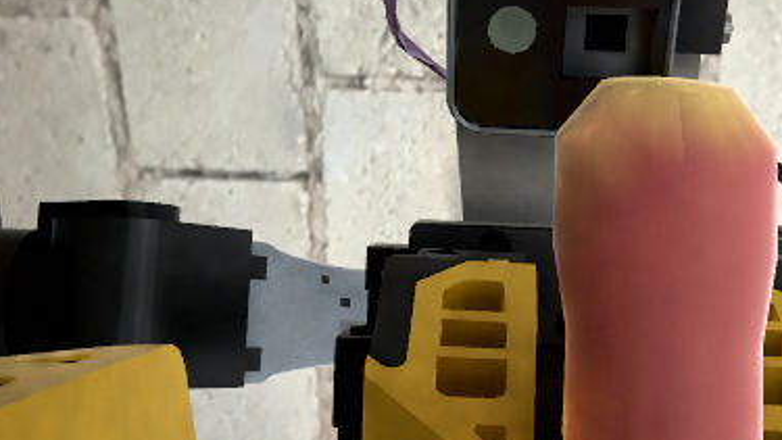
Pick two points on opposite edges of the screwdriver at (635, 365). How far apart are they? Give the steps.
Physical size ~ 2.4 cm
Edges: (565, 365), (763, 365)
Size in the image = 763 - 565 = 198 px
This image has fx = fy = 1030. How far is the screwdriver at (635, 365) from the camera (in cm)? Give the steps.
Distance from the camera = focal length * physical size / size in the image = 1030 * 2.4 / 198 = 12.5 cm
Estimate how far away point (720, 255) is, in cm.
11.6
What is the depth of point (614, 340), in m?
0.121
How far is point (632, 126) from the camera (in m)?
0.115
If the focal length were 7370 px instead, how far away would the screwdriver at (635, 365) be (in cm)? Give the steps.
Distance from the camera = focal length * physical size / size in the image = 7370 * 2.4 / 198 = 89.3 cm
